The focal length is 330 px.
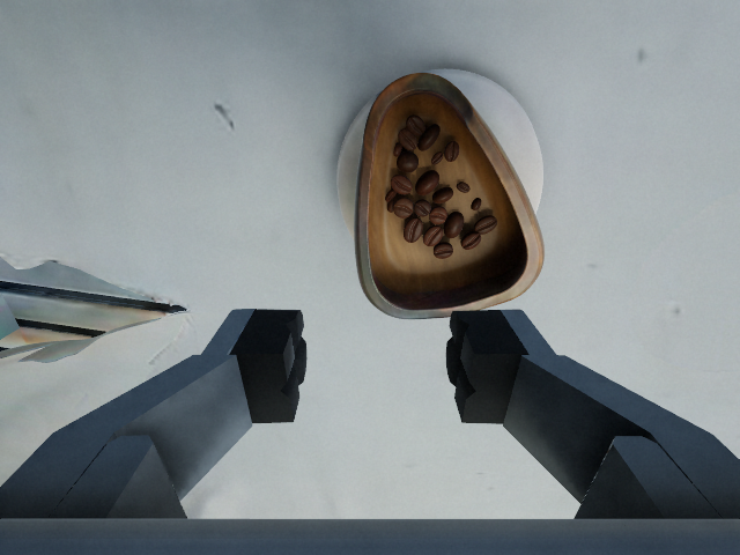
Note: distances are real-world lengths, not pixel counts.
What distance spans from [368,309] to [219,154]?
0.144m

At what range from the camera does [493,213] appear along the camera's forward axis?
0.141 meters

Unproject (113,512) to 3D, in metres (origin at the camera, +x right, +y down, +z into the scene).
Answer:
(-0.027, 0.025, 0.035)

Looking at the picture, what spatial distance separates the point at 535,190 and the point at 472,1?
0.096 meters

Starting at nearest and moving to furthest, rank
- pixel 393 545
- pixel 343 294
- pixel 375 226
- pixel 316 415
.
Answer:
pixel 393 545 → pixel 375 226 → pixel 343 294 → pixel 316 415

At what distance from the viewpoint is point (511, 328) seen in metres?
0.065

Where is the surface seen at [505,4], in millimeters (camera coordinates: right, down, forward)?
(65, -130, 157)

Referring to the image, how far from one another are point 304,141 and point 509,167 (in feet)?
0.422

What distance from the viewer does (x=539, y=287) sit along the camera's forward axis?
22.6cm

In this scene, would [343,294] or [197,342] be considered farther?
[197,342]

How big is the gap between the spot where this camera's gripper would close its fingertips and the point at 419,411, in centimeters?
24.7

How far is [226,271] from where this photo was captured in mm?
248

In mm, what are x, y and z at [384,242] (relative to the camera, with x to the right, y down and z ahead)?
(7, -16, 153)

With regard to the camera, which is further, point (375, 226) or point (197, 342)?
point (197, 342)

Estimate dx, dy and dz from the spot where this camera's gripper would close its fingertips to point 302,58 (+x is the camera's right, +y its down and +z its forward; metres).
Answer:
(-0.038, -0.130, 0.098)

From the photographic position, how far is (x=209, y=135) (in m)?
0.202

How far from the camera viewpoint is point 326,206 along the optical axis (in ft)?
0.705

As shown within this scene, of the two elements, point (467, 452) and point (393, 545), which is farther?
point (467, 452)

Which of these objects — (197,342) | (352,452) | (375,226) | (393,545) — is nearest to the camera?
(393,545)

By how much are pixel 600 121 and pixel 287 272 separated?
0.210 metres

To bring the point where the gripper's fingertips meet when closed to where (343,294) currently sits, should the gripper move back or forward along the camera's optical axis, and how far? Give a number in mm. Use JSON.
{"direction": "forward", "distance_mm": 167}

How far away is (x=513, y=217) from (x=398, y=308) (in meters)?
0.061

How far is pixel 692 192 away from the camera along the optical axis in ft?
0.615

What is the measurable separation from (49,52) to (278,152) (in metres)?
0.138

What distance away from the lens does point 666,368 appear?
0.246m

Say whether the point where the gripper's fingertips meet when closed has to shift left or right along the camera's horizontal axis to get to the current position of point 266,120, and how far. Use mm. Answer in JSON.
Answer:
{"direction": "left", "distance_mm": 62}

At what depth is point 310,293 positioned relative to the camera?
0.817ft
